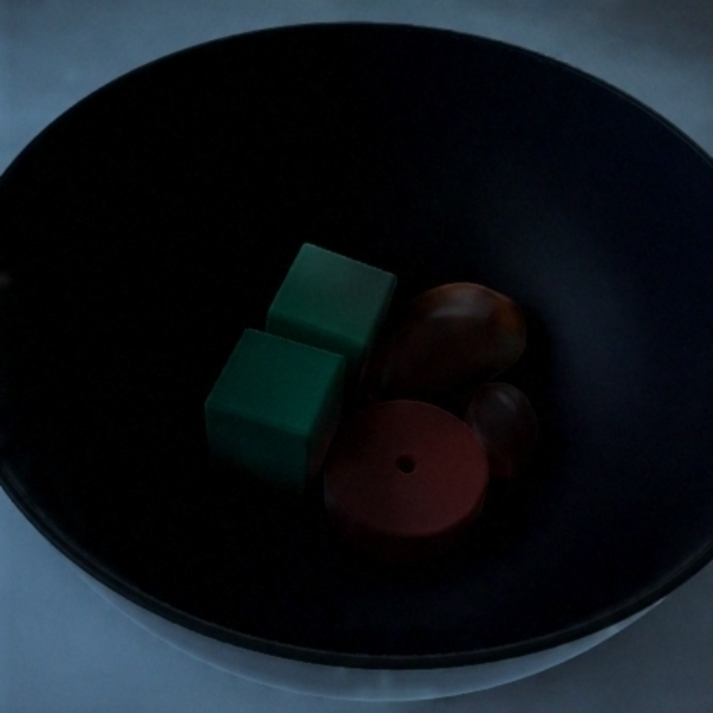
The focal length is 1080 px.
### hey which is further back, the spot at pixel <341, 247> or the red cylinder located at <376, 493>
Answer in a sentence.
The spot at pixel <341, 247> is the farther one.

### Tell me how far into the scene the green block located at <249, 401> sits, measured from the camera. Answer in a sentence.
I'd say 0.241m.

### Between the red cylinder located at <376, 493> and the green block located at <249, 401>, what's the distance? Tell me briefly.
About 0.035m apart.

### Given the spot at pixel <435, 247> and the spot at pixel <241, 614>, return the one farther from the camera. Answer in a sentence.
It's the spot at pixel <435, 247>.

